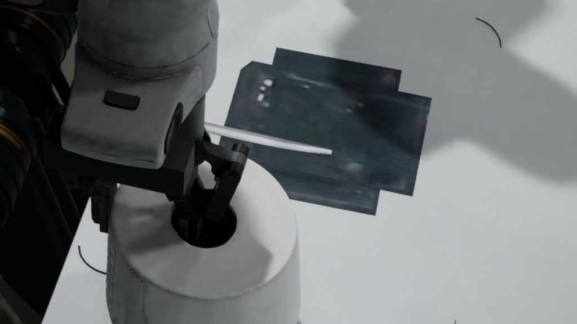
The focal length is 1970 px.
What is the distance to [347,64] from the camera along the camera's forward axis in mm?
1648

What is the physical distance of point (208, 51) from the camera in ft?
3.984

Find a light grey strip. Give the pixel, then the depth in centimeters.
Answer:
(241,134), 158.9 centimeters

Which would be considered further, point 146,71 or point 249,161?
point 249,161

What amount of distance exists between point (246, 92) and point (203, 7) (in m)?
0.440

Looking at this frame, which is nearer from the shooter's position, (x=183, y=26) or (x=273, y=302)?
(x=183, y=26)

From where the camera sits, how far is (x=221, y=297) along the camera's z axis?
51.90 inches

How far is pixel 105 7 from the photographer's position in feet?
3.815

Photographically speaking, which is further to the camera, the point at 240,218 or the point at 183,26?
the point at 240,218

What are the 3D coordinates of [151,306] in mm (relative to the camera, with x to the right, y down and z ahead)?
(-93, 98, 1341)

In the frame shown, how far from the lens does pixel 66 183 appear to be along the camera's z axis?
1.348m

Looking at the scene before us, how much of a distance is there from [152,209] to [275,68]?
308 mm

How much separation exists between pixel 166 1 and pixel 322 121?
0.468m

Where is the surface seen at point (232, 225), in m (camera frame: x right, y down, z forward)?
(-0.039, 0.044, 1.378)

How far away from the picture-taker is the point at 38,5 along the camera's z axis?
3.844 feet

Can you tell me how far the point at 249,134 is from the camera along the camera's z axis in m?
1.590

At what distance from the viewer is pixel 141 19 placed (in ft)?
3.811

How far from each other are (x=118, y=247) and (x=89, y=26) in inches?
8.13
